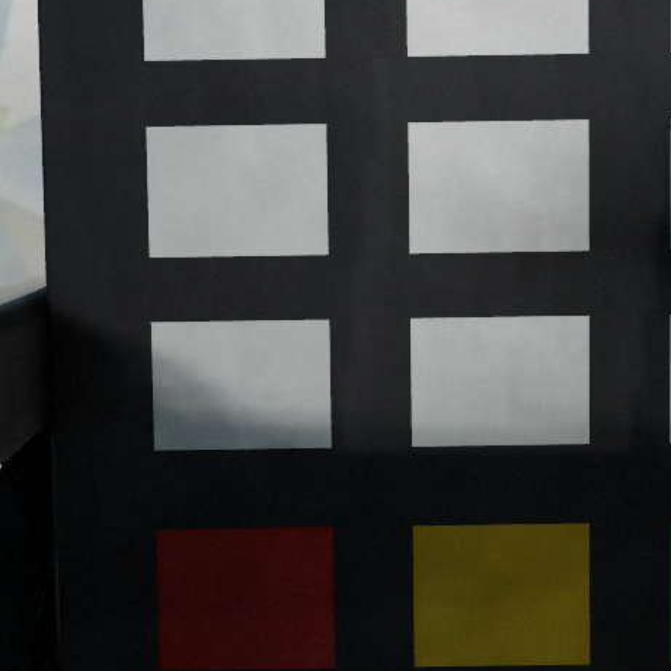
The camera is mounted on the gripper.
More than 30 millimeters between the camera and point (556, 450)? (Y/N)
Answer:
Y
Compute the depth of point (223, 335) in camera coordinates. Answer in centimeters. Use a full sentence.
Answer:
The range from the camera to point (223, 335) is 6.5 centimeters.
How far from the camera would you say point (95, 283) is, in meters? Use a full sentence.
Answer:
The camera sees point (95, 283) at a depth of 0.064 meters.
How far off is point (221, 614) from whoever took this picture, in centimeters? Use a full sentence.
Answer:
In this image, the depth of point (221, 614) is roughly 6.7 centimeters.
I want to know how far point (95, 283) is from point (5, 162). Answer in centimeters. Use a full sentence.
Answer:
The Euclidean distance from point (95, 283) to point (5, 162) measures 11.2 centimeters.
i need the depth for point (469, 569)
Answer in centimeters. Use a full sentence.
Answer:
The distance between the lens and point (469, 569) is 6.7 centimeters.
